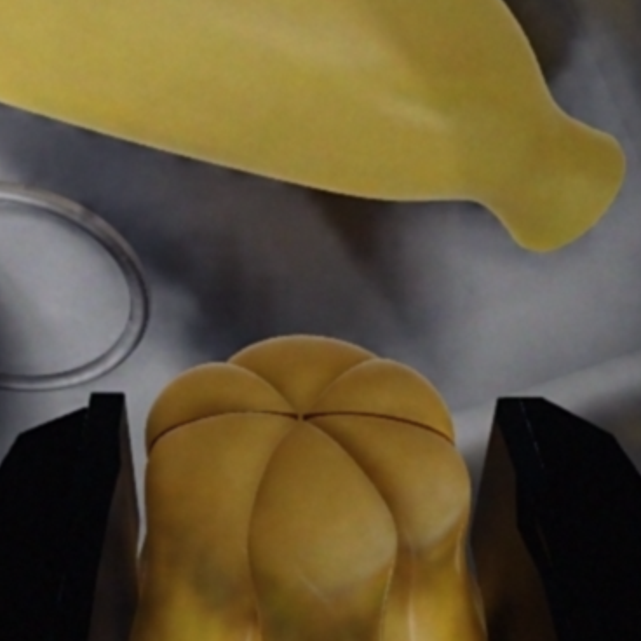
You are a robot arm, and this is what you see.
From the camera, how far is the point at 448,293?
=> 16.1 cm
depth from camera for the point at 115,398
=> 11.7 cm
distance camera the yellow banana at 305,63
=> 9.6 cm
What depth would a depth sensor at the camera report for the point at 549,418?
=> 12.0 cm
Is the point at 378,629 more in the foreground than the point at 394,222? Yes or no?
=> Yes
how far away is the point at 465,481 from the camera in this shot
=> 11.0 cm
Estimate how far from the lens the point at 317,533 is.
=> 10.0 cm
